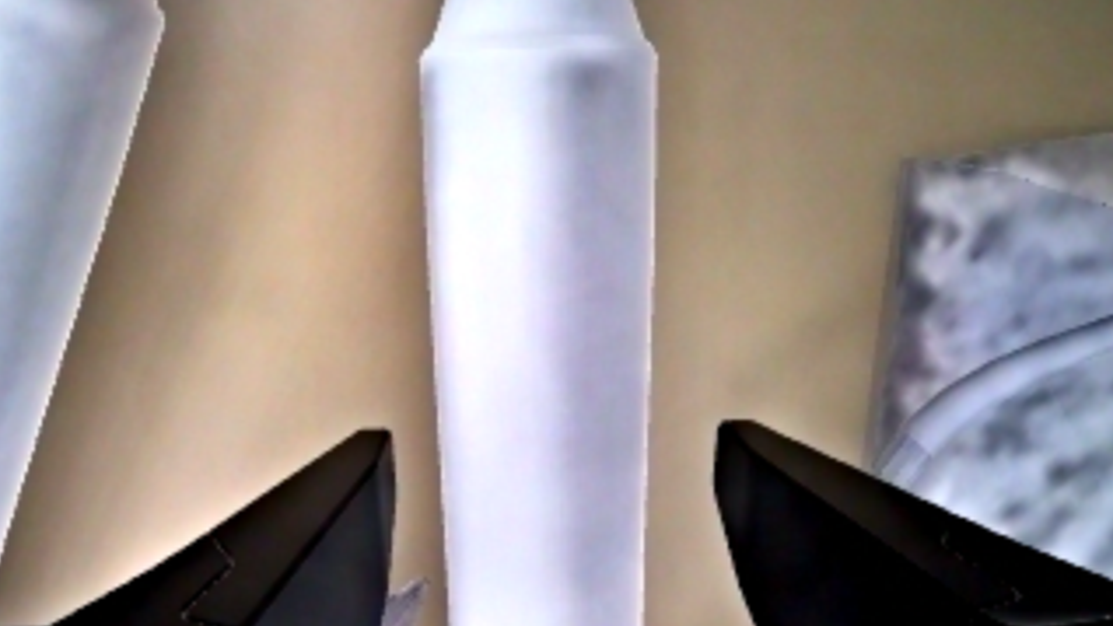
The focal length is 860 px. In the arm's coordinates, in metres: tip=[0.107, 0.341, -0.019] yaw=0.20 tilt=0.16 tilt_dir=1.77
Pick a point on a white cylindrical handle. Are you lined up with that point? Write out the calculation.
White cylindrical handle: at (551, 57)
Going straight down, the gripper lands at: (541, 399)
Gap right in the picture ≈ 0.000 m
Gap up in the picture ≈ 0.050 m
Picture right, in the arm's axes = (cos(yaw), sin(yaw)) = (cos(0.20), sin(0.20)) = (0.980, 0.199)
Picture up, in the arm's axes = (-sin(yaw), cos(yaw)) = (-0.199, 0.980)
Move = gap right × picture right + gap up × picture up = 0.000 × (0.980, 0.199) + 0.050 × (-0.199, 0.980) = (-0.010, 0.049) m
Goal = tip + move = (0.107, 0.341) + (-0.010, 0.049) = (0.097, 0.390) m
Length of the move = √((-0.010)² + 0.049²) = 0.050 m
Lined up (within 0.02 m)? 0.050 ≥ 0.02, so no
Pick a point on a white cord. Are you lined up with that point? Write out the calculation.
White cord: at (1083, 340)
Going straight down, the gripper lands at: (541, 399)
Gap right in the picture ≈ 0.076 m
Gap up in the picture ≈ 0.012 m
Picture right, in the arm's axes = (cos(yaw), sin(yaw)) = (cos(0.20), sin(0.20)) = (0.980, 0.199)
Picture up, in the arm's axes = (-sin(yaw), cos(yaw)) = (-0.199, 0.980)
Move = gap right × picture right + gap up × picture up = 0.076 × (0.980, 0.199) + 0.012 × (-0.199, 0.980) = (0.072, 0.027) m
Goal = tip + move = (0.107, 0.341) + (0.072, 0.027) = (0.179, 0.368) m
Length of the move = √(0.072² + 0.027²) = 0.077 m
Lined up (within 0.02 m)? 0.077 ≥ 0.02, so no
